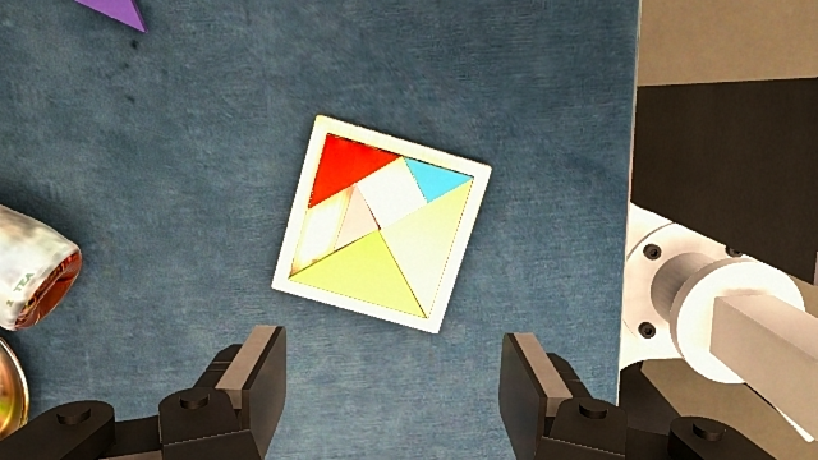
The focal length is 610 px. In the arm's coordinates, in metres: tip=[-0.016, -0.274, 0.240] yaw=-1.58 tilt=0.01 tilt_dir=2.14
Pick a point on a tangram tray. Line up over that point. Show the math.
Tangram tray: at (307, 243)
Where the gripper would land: (397, 203)
Gap right in the picture ≈ -0.059 m
Gap up in the picture ≈ -0.030 m
Picture right, in the arm's axes = (cos(yaw), sin(yaw)) = (cos(-1.58), sin(-1.58)) = (-0.009, -1.000)
Picture up, in the arm's axes = (-sin(yaw), cos(yaw)) = (1.000, -0.009)
Move = gap right · picture right + gap up · picture up = -0.059 · (-0.009, -1.000) + (-0.030) · (1.000, -0.009) = (-0.029, 0.059) m
Goal = tip + move = (-0.016, -0.274) + (-0.029, 0.059) = (-0.045, -0.215) m
Distance to move = √((-0.029)² + 0.059²) = 0.066 m
Lined up to begin with (within 0.02 m)? 0.066 ≥ 0.02, so no
